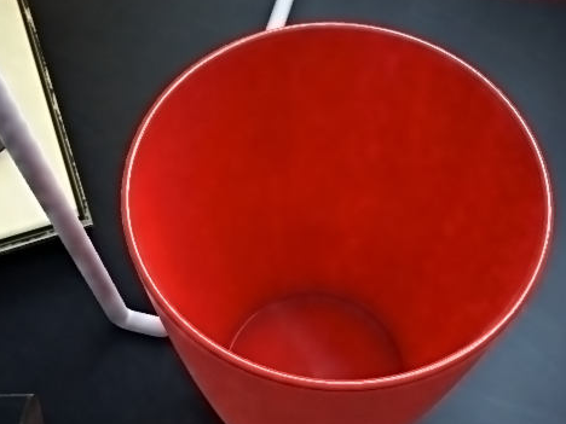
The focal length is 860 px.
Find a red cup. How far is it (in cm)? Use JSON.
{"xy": [406, 248], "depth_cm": 21.7}
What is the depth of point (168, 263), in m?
0.185
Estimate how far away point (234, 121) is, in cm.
18.4
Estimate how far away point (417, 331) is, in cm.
22.7
